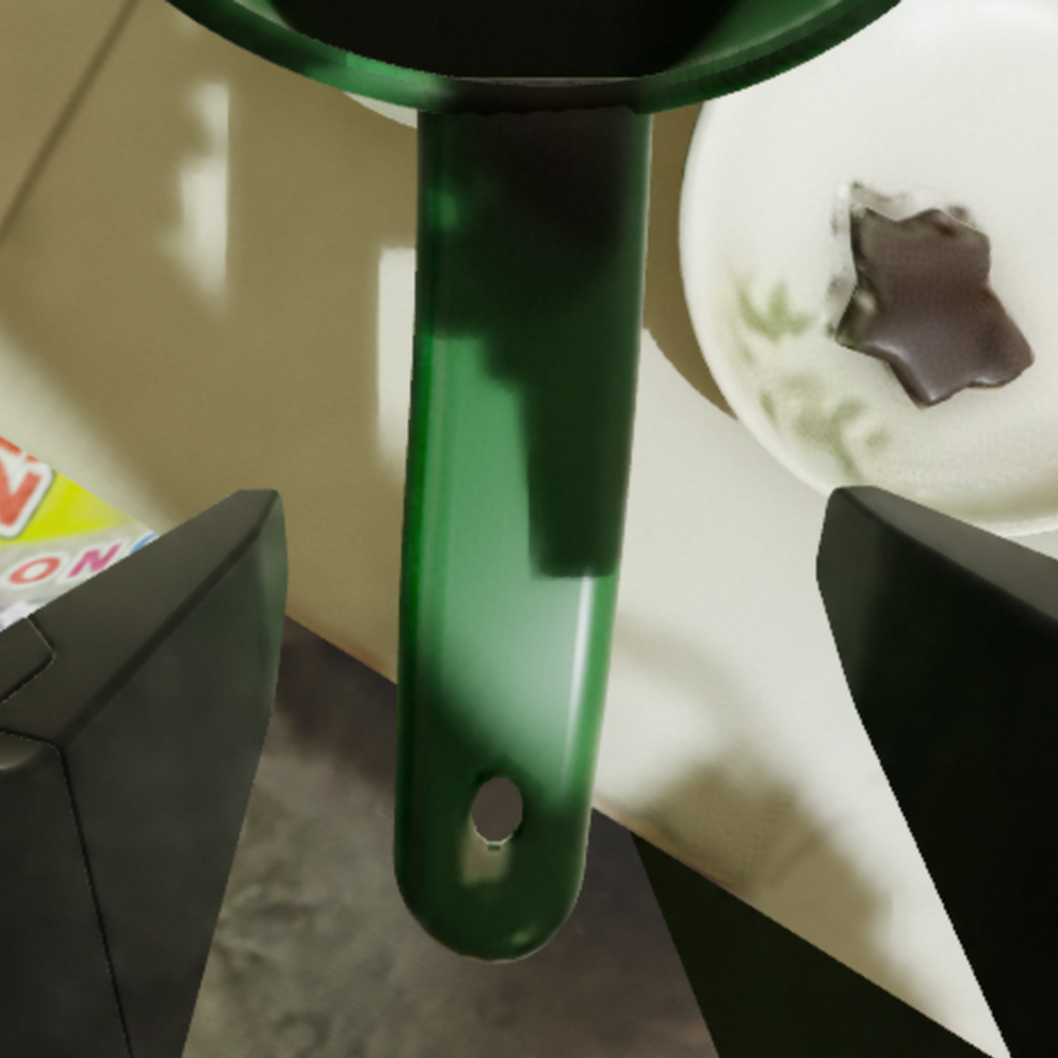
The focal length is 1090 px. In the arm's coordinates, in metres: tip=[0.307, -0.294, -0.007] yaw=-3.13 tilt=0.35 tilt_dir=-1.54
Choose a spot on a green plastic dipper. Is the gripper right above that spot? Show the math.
Green plastic dipper: pixel (507, 630)
Spot straight below the gripper: (531, 503)
Offset right in the image ≈ -0.002 m
Offset up in the image ≈ -0.016 m
Image right, in the arm's axes = (cos(yaw), sin(yaw)) = (cos(-3.13), sin(-3.13)) = (-1.000, -0.012)
Image up, in the arm's axes = (-sin(yaw), cos(yaw)) = (0.012, -1.000)
Move = offset right * image right + offset up * image up = -0.002 * (-1.000, -0.012) + (-0.016) * (0.012, -1.000) = (0.002, 0.016) m
New position = tip + move = (0.307, -0.294) + (0.002, 0.016) = (0.309, -0.278) m
Distance to move = sqrt(0.002^2 + 0.016^2) = 0.016 m
Lined up (within 0.02 m)? 0.016 < 0.02, so yes
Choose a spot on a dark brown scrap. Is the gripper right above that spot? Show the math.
Dark brown scrap: pixel (947, 288)
Spot straight below the gripper: (531, 503)
Offset right in the image ≈ 0.090 m
Offset up in the image ≈ 0.032 m
Image right, in the arm's axes = (cos(yaw), sin(yaw)) = (cos(-3.13), sin(-3.13)) = (-1.000, -0.012)
Image up, in the arm's axes = (-sin(yaw), cos(yaw)) = (0.012, -1.000)
Move = offset right * image right + offset up * image up = 0.090 * (-1.000, -0.012) + 0.032 * (0.012, -1.000) = (-0.090, -0.033) m
New position = tip + move = (0.307, -0.294) + (-0.090, -0.033) = (0.217, -0.327) m
Distance to move = sqrt((-0.090)^2 + (-0.033)^2) = 0.096 m
Lined up (within 0.02 m)? 0.096 >= 0.02, so no
